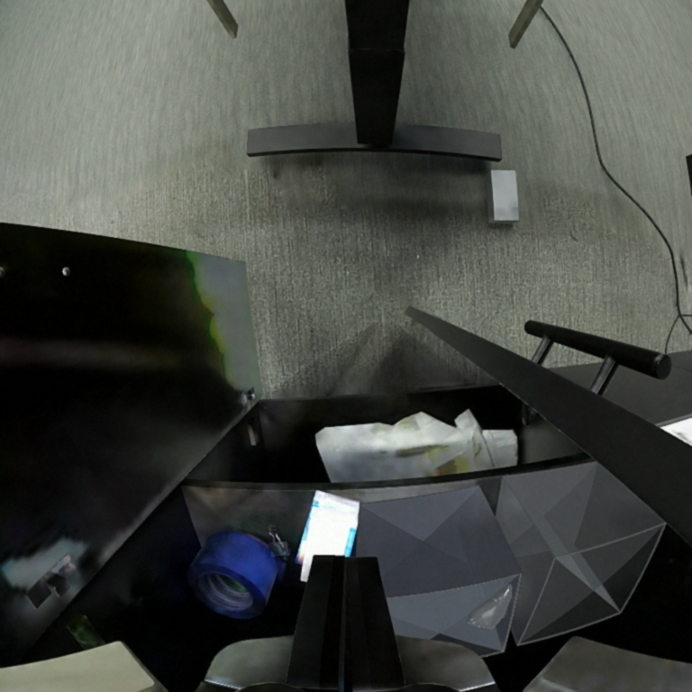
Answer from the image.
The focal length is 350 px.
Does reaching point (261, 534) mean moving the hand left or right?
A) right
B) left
B) left
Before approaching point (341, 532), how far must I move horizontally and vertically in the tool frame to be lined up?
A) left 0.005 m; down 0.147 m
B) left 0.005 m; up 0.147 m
A) left 0.005 m; down 0.147 m
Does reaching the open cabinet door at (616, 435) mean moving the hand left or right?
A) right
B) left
A) right
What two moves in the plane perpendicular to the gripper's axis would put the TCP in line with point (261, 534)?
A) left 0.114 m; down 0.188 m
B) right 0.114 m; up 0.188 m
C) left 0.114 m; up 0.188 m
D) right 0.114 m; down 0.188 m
A) left 0.114 m; down 0.188 m
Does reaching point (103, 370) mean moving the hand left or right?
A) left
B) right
A) left
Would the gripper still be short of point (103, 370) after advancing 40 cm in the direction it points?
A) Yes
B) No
B) No
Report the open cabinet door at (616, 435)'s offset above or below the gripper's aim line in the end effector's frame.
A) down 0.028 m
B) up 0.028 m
B) up 0.028 m
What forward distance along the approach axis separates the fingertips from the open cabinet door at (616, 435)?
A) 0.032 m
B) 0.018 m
B) 0.018 m
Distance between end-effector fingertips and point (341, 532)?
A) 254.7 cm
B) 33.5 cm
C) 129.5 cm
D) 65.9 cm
B) 33.5 cm
